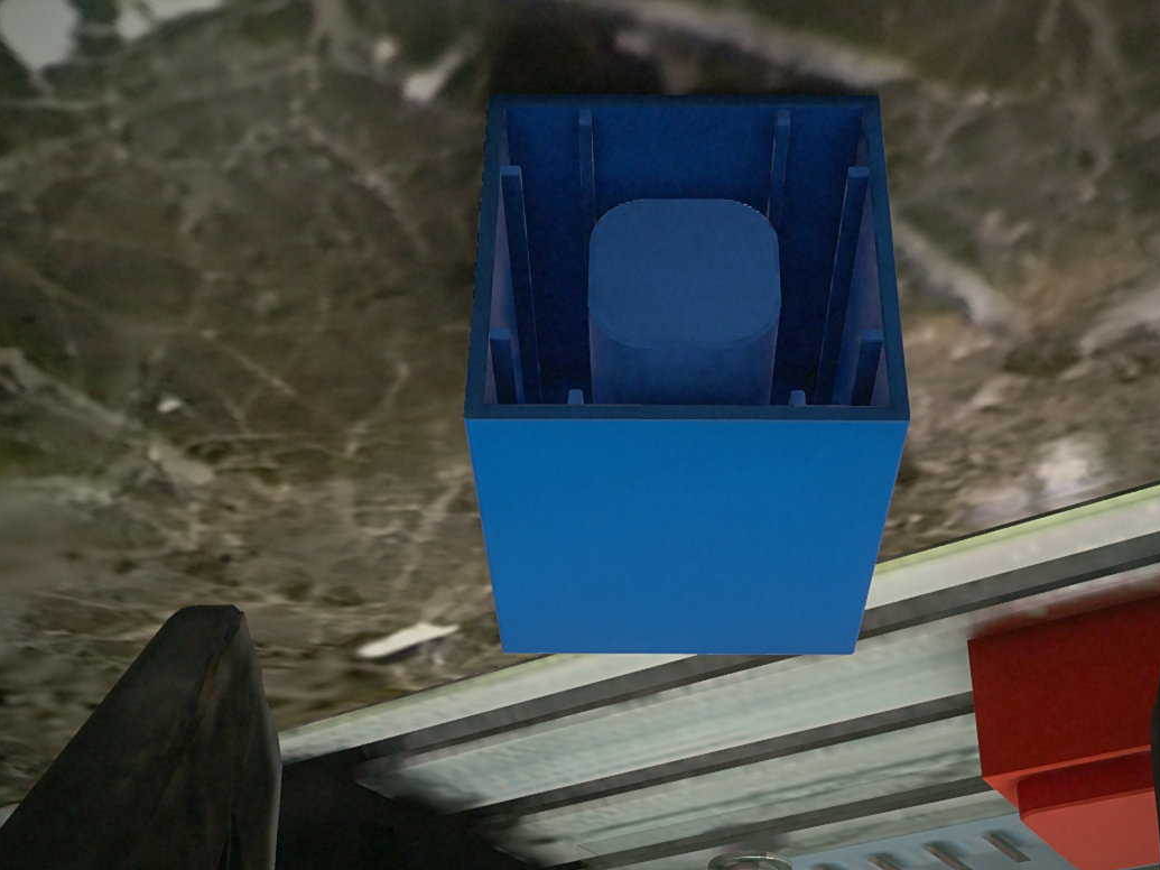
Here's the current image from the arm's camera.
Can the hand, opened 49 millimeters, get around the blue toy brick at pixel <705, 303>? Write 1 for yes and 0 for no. 1
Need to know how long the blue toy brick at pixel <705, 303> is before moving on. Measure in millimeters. about 48 millimeters
